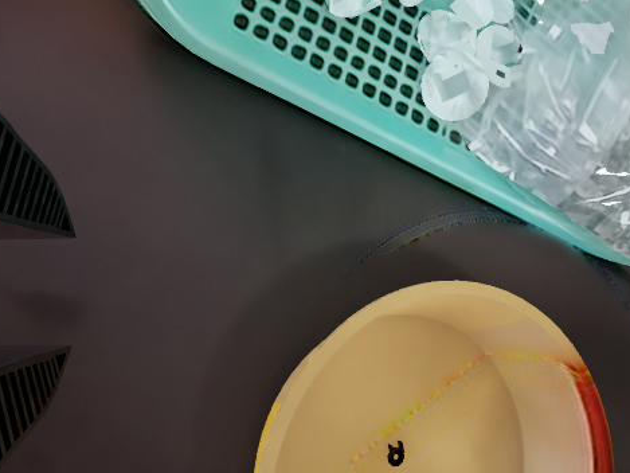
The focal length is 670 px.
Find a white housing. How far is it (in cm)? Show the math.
Location: (462, 93)
Opposite edges: (454, 51), (454, 120)
Apparent size = 120 - 51 = 69 px
True size ≈ 3.6 cm
Depth = focal length · true size / apparent size = 670 · 3.6 / 69 = 35.0 cm
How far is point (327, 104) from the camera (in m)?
0.340
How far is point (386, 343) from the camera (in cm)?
35.9
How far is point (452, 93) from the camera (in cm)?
37.2
